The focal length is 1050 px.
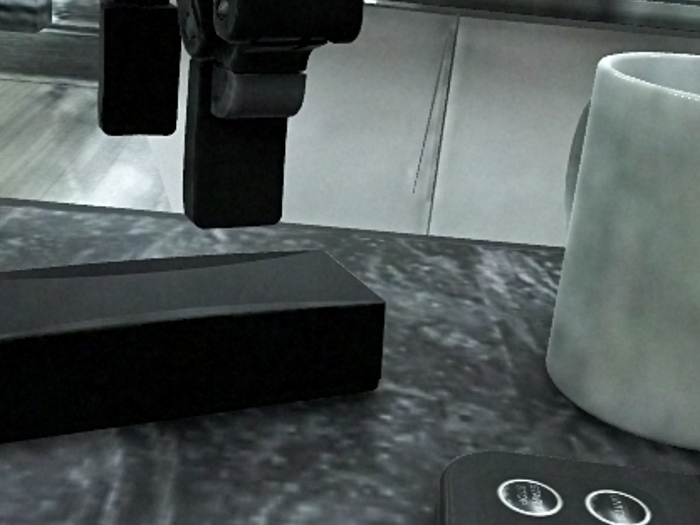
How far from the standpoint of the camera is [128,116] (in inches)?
11.81

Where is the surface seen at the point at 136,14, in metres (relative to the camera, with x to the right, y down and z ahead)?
(-0.059, -0.069, 0.292)

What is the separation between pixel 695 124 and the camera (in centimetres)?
26.2

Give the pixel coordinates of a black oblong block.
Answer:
[101,321]

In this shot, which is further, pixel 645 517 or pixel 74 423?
pixel 74 423

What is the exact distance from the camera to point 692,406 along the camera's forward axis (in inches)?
11.19

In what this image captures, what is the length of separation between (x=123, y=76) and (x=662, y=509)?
0.597 feet

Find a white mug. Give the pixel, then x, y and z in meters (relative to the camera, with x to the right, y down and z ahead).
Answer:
(694, 336), at (0.091, 0.019, 0.278)

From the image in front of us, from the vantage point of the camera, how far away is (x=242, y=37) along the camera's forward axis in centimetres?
19.6

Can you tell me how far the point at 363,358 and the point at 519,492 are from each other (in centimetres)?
7.6

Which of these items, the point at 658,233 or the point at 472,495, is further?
the point at 658,233

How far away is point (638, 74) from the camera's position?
12.67 inches

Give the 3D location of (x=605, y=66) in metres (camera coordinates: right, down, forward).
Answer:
(0.070, -0.054, 0.291)

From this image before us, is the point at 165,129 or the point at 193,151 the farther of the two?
the point at 165,129

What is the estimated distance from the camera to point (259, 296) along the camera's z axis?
11.39 inches

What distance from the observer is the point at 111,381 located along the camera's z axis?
26.4cm

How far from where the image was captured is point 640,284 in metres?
0.282

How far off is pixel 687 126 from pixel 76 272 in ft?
0.547
